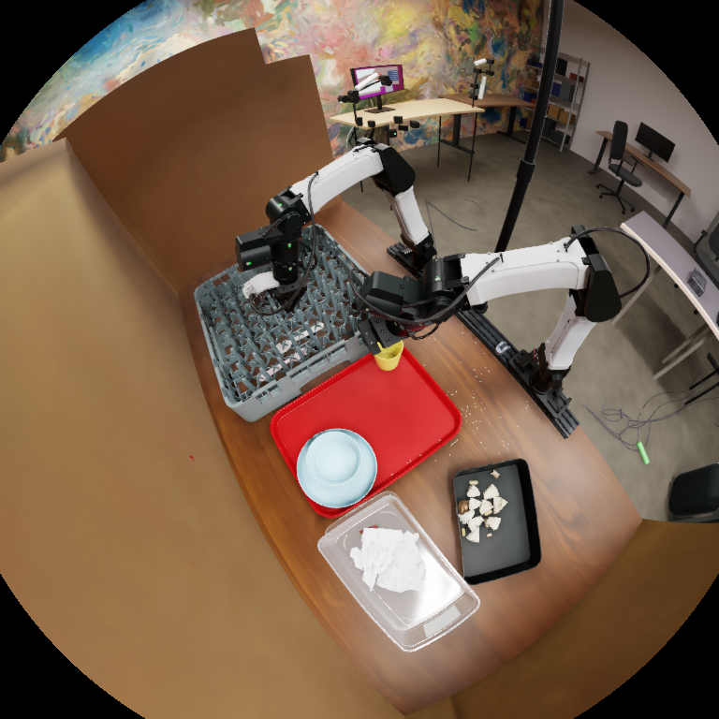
Tell me the distance between the camera and the clear plastic bin near <417, 636>. Report lengths in centimetres. Roughly is fine.
39 cm
What distance separates the grey dishwasher rack near <326, 359> from the camera (centimetres)? Roughly is fine.
71 cm
distance camera the white crumpled tissue near <405, 570>
Report lengths in centimetres. Roughly is fine.
49 cm
Of the black bin near <521, 525> and pixel <95, 489>, which has the smaller depth?
pixel <95, 489>
distance camera the light blue bowl near <336, 448>
Report lengths in centimetres. Roughly is fine.
64 cm
